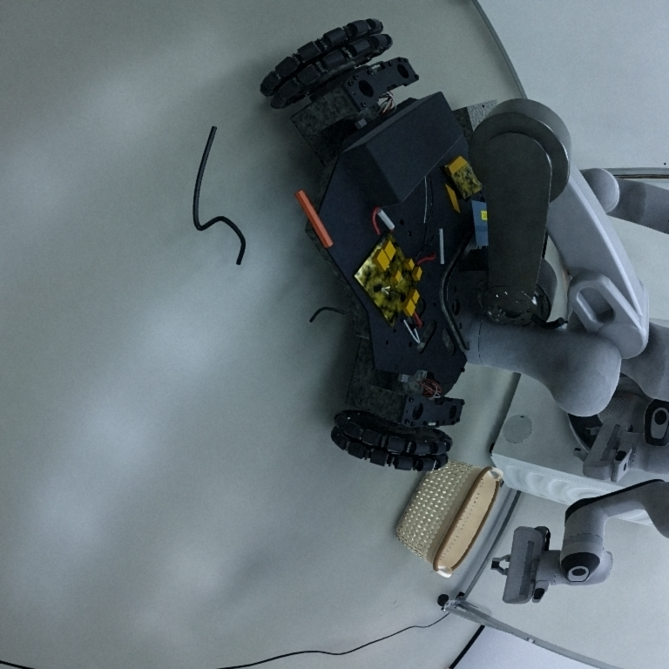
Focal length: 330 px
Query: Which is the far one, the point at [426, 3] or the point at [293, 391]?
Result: point at [426, 3]
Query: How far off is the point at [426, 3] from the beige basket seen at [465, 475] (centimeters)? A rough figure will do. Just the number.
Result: 141
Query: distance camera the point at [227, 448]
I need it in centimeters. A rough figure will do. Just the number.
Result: 42
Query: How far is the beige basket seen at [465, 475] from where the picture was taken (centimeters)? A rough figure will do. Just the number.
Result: 68
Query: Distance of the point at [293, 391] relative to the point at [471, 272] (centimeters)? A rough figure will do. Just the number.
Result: 33
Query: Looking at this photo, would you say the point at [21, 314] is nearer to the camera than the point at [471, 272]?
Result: yep
